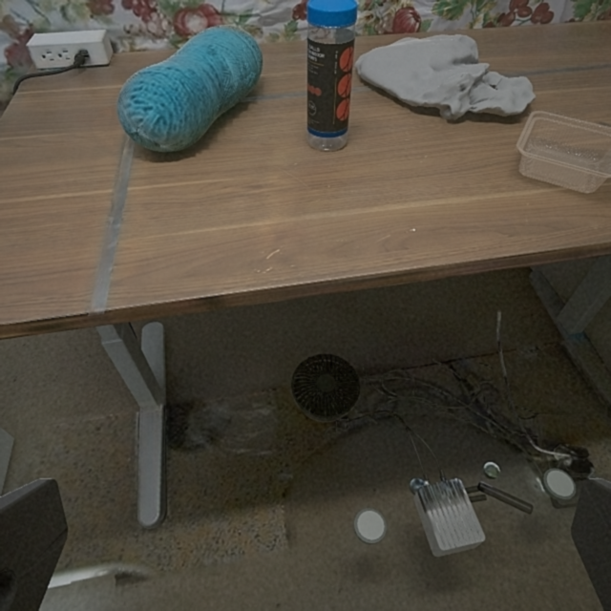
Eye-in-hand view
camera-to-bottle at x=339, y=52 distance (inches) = 21.8
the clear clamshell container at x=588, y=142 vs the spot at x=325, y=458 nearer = clear clamshell container at x=588, y=142
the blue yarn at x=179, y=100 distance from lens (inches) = 23.2
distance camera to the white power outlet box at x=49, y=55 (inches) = 33.0
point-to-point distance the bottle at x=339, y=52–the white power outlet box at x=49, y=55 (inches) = 24.8
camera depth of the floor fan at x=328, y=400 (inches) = 50.9
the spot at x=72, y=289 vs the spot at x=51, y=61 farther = spot at x=51, y=61
